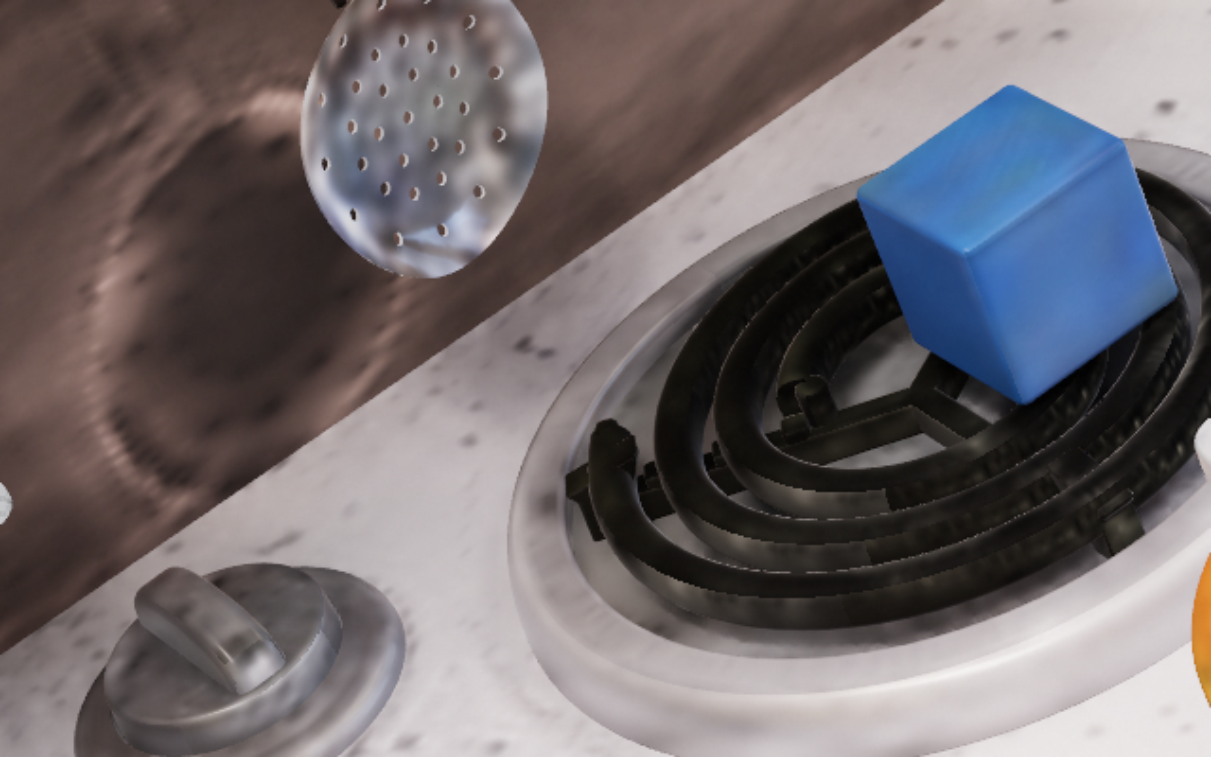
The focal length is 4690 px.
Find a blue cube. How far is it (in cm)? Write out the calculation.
Location: (973, 226)
Opposite edges: (942, 130), (1097, 353)
Span in the image = √((1097 - 942)² + (353 - 130)²) = 272 px
Real span ≈ 4.0 cm
Depth = focal length · real span / span in the image = 4690 · 4.0 / 272 = 69.0 cm
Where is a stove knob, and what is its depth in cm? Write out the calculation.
Location: (228, 674)
Opposite edges: (106, 664), (338, 654)
Span in the image = √((338 - 106)² + (664 - 654)²) = 232 px
Real span ≈ 3.8 cm
Depth = focal length · real span / span in the image = 4690 · 3.8 / 232 = 76.8 cm
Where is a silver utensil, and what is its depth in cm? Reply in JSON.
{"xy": [375, 218], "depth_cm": 69.1}
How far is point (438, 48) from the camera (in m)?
0.70
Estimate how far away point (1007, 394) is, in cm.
68.1
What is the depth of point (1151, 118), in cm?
76.4
